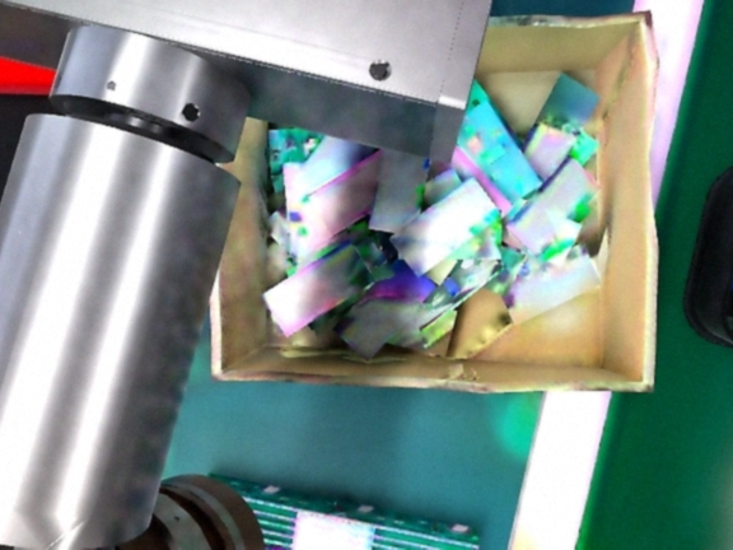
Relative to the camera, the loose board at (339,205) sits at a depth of 38 cm.
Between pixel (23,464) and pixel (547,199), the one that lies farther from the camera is pixel (547,199).
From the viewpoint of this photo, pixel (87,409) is 13 cm away.
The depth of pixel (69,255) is 13 cm.
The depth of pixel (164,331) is 14 cm.
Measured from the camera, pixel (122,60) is 14 cm away.
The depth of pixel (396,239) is 36 cm.
